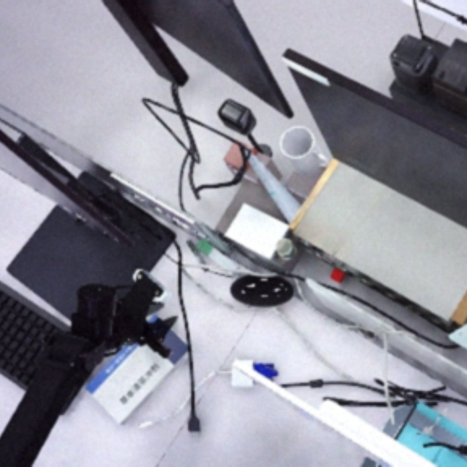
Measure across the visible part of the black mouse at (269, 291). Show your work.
True size ≈ 11.6 cm
Edges: (230, 289), (294, 293)
Apparent size = √((294 - 230)² + (293 - 289)²) = 64 px
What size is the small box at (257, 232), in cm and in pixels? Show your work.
True size ≈ 7.1 cm
Edges: (248, 249), (267, 214)
Apparent size = √((267 - 248)² + (249 - 214)²) = 40 px
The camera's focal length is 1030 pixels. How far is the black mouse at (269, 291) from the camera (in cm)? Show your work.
Depth = focal length × true size / apparent size = 1030 × 11.6 / 64 = 186.7 cm
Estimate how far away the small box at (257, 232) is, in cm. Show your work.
Depth = focal length × true size / apparent size = 1030 × 7.1 / 40 = 182.8 cm
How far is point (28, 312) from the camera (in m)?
1.919
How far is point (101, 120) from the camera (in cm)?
205.6
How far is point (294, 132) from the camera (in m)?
1.791
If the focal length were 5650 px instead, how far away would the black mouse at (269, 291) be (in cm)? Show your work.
Depth = focal length × true size / apparent size = 5650 × 11.6 / 64 = 1024.1 cm
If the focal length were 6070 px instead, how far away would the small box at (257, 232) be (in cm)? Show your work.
Depth = focal length × true size / apparent size = 6070 × 7.1 / 40 = 1077.4 cm
